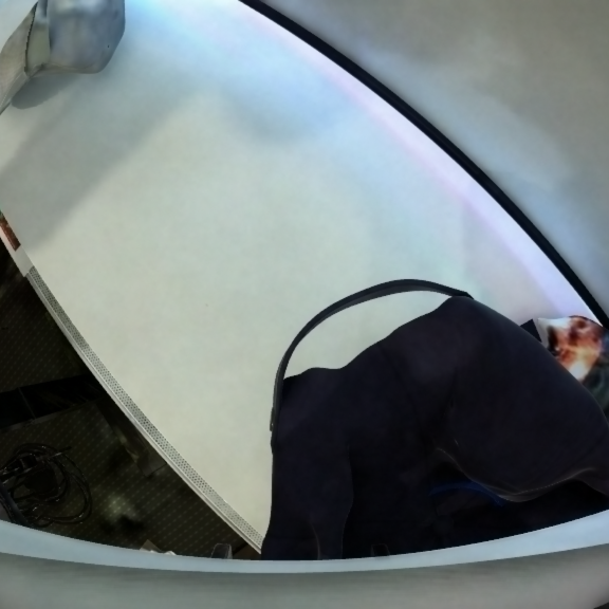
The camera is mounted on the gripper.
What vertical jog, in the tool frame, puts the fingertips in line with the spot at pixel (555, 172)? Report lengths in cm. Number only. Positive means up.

23

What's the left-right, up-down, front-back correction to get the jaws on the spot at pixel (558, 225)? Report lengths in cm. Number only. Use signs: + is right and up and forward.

(24, 20, 13)

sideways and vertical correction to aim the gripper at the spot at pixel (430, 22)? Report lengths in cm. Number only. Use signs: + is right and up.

(10, 33)

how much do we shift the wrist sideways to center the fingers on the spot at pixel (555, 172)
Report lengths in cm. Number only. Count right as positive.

21

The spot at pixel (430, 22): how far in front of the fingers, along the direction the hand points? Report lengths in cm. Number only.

5

